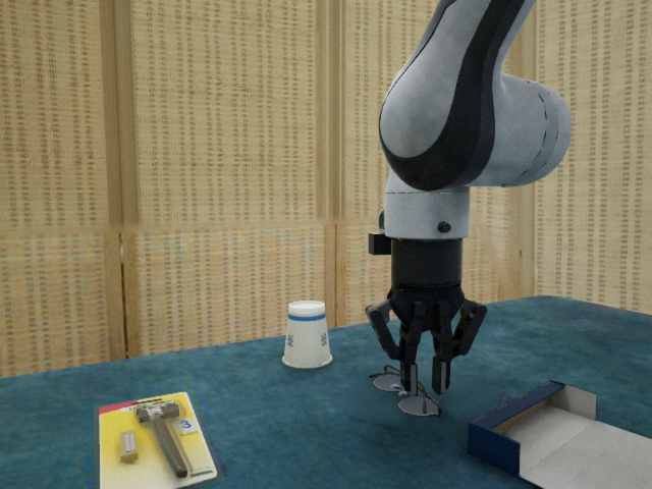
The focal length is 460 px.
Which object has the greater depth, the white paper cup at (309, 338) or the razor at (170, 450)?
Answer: white paper cup
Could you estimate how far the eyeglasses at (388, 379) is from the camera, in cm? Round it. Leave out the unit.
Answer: 59
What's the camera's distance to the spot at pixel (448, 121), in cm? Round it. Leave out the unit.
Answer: 31
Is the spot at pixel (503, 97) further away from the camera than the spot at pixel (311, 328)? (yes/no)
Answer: No.
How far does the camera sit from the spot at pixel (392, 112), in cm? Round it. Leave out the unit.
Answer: 34
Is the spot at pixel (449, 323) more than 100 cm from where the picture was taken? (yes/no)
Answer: No.
